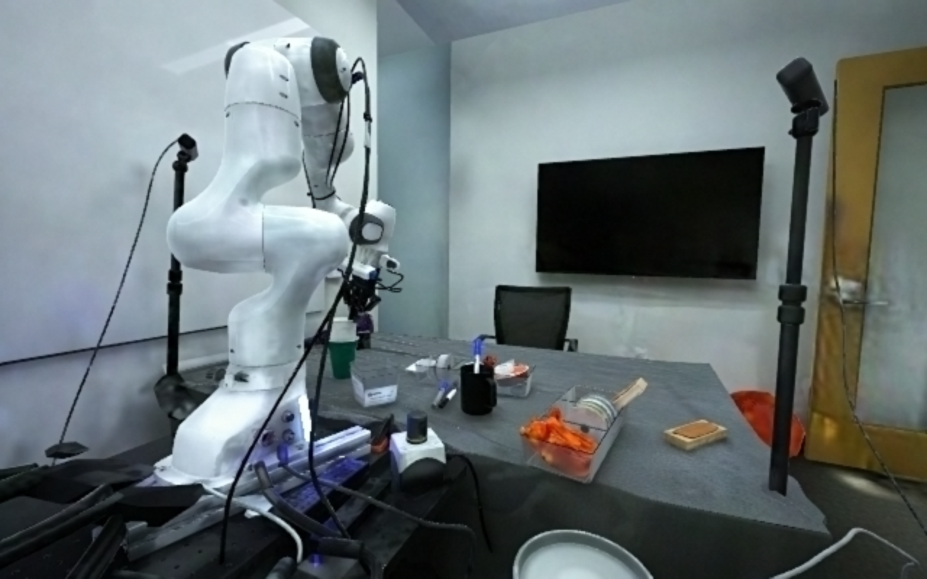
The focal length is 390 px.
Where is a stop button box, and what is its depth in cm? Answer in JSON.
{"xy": [410, 452], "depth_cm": 61.1}
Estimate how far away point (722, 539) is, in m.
0.573
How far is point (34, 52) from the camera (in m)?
0.901
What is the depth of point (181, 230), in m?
0.543
